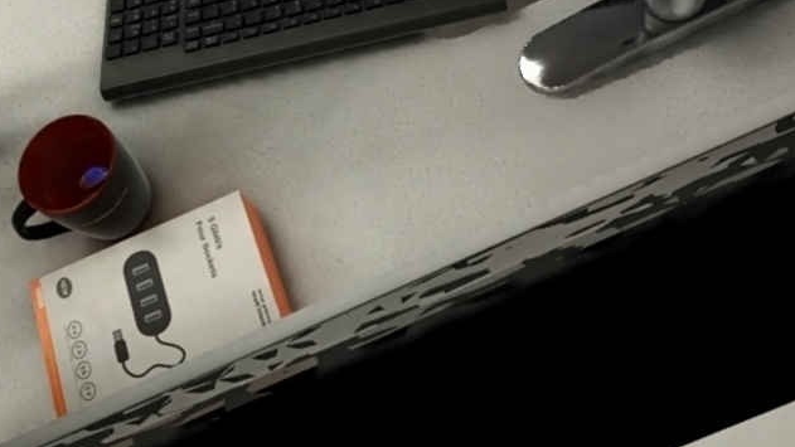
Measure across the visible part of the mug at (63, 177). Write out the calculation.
Real span ~ 10.4 cm
Opposite edges: (17, 177), (146, 177)
Apparent span = 146 - 17 = 129 px
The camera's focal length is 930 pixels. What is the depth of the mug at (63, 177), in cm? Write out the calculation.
Distance = focal length * real span / apparent span = 930 * 10.4 / 129 = 75.0 cm
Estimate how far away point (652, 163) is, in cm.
59.2
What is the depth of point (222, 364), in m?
0.628
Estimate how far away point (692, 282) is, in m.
1.492
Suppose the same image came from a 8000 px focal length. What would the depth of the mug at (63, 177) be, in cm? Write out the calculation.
Distance = focal length * real span / apparent span = 8000 * 10.4 / 129 = 645.0 cm
